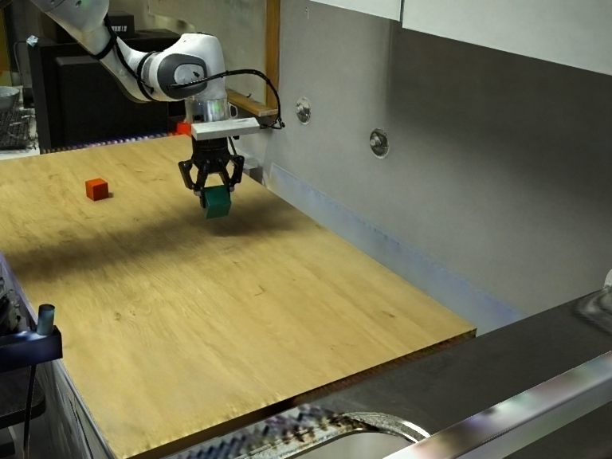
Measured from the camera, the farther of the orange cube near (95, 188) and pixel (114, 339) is the orange cube near (95, 188).
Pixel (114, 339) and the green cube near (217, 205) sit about 0.42 meters from each other.
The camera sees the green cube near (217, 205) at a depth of 1.50 meters.
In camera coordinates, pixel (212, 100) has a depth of 1.45 meters.
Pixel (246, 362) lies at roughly 1.13 meters from the camera.
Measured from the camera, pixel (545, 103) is 1.49 meters away.
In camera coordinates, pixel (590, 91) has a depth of 1.39 meters.
